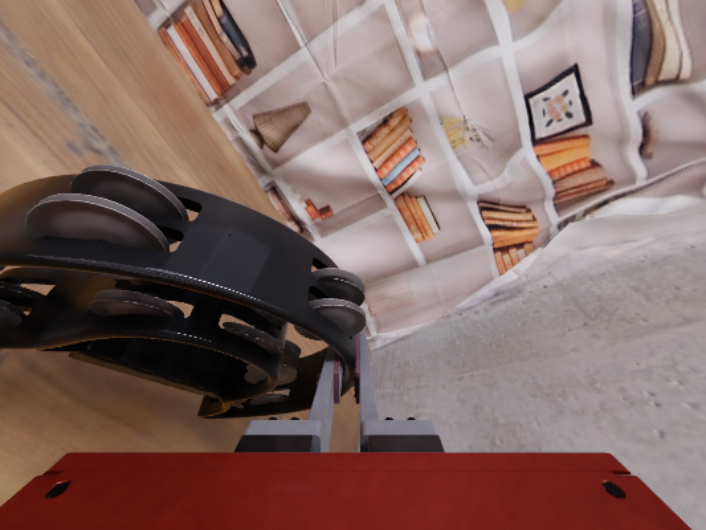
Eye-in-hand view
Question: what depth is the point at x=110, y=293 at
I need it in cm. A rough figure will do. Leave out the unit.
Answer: 11

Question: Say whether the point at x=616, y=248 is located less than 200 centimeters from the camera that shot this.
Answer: yes

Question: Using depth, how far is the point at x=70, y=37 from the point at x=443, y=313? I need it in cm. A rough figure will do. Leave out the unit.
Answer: 86

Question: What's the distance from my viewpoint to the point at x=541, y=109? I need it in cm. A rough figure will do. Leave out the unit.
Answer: 49

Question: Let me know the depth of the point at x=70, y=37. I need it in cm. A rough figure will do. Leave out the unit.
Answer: 34

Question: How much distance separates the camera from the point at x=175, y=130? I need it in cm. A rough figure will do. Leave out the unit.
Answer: 44

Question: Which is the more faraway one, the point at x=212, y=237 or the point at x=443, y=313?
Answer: point at x=443, y=313

